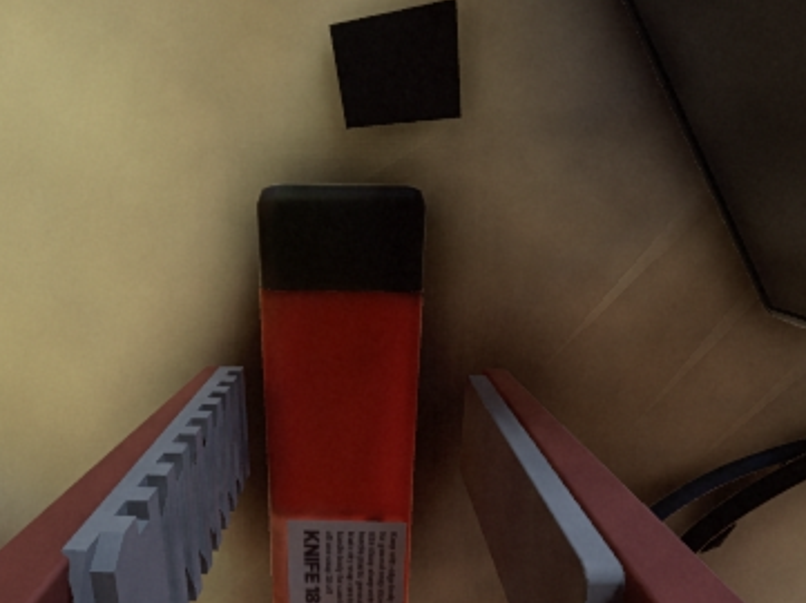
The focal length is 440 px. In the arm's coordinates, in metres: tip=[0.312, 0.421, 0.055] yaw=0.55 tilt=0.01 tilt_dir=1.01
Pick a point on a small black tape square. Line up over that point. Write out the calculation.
Small black tape square: at (411, 88)
Going straight down, the gripper lands at: (354, 396)
Offset right in the image ≈ 0.009 m
Offset up in the image ≈ 0.054 m
Image right, in the arm's axes = (cos(yaw), sin(yaw)) = (cos(0.55), sin(0.55)) = (0.853, 0.523)
Image up, in the arm's axes = (-sin(yaw), cos(yaw)) = (-0.523, 0.853)
Move = offset right · image right + offset up · image up = 0.009 · (0.853, 0.523) + 0.054 · (-0.523, 0.853) = (-0.021, 0.051) m
Goal = tip + move = (0.312, 0.421) + (-0.021, 0.051) = (0.291, 0.472) m
Distance to move = √((-0.021)² + 0.051²) = 0.055 m
Lined up already (within 0.02 m)? 0.055 ≥ 0.02, so no
